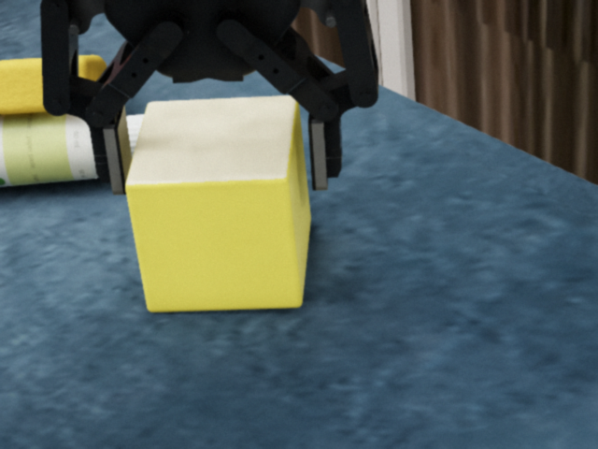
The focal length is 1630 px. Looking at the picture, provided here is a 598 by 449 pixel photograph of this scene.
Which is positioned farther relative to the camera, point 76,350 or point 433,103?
point 433,103

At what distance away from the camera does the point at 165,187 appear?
2.348 ft

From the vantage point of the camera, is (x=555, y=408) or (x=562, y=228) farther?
(x=562, y=228)

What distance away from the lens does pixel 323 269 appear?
2.540 feet

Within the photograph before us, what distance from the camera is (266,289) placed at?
744 millimetres

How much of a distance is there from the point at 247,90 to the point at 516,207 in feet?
0.630

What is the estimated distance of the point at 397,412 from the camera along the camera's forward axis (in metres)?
0.687

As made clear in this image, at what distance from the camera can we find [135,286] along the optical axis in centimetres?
77.7

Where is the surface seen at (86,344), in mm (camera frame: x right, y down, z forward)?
(-97, 55, 744)

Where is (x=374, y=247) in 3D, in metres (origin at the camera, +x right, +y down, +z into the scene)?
(0.036, 0.011, 0.785)

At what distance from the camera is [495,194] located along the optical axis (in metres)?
0.813

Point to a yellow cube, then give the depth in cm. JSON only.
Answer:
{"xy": [251, 210], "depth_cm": 71.9}

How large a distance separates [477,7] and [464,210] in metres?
0.483

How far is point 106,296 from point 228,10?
0.161m

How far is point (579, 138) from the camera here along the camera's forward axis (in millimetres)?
1249

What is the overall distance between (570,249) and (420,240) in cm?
7.1

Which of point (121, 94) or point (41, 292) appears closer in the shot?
point (121, 94)

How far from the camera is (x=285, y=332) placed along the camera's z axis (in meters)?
0.738
